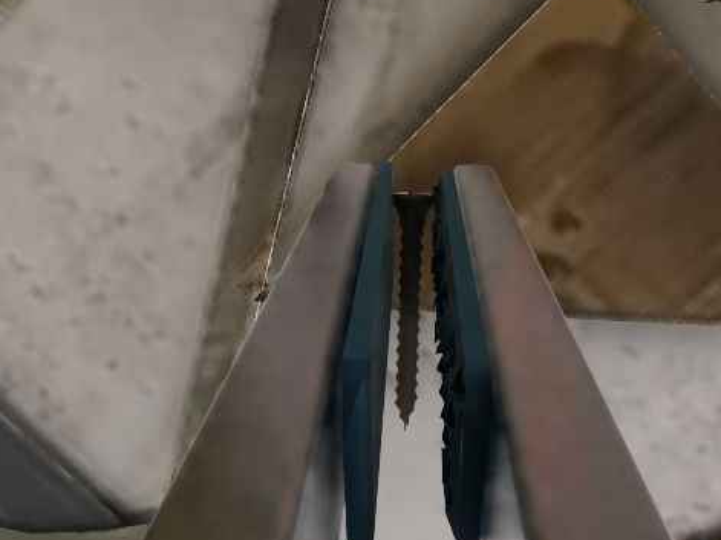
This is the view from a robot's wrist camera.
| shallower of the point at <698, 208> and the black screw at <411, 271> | the black screw at <411, 271> |
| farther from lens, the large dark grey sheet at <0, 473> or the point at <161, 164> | the large dark grey sheet at <0, 473> |
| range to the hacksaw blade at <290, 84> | 5.4 inches |
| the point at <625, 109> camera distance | 4.4 inches |
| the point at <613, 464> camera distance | 1.4 inches |
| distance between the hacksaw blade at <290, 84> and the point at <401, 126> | 1.0 inches |
